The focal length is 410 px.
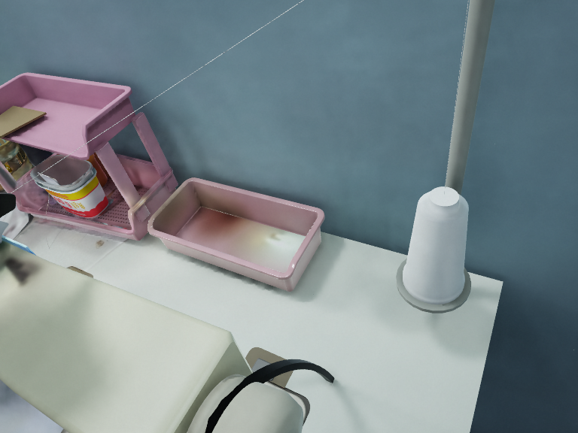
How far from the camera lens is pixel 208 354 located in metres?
0.269

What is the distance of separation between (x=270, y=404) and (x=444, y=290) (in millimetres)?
227

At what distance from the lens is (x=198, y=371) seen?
26.2cm

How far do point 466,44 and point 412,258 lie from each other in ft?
0.638

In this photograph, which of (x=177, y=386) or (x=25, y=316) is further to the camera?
(x=25, y=316)

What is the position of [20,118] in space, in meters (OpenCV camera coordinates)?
(-0.421, -0.154, 0.648)

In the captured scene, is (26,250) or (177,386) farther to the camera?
(26,250)

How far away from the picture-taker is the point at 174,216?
65.3cm

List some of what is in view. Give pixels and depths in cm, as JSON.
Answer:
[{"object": "white cone", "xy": [448, 213], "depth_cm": 34.8}, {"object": "pink tray", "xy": [252, 239], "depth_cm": 62.9}]

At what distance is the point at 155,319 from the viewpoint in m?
0.296

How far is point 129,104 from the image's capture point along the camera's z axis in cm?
59.5

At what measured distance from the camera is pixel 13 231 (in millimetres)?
739

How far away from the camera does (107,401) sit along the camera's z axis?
259mm

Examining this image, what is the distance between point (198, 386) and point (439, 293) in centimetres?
25.5

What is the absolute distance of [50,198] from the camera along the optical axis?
0.769 m

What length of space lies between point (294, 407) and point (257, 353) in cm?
24.9

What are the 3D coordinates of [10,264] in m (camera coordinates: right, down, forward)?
(-0.245, 0.042, 0.363)
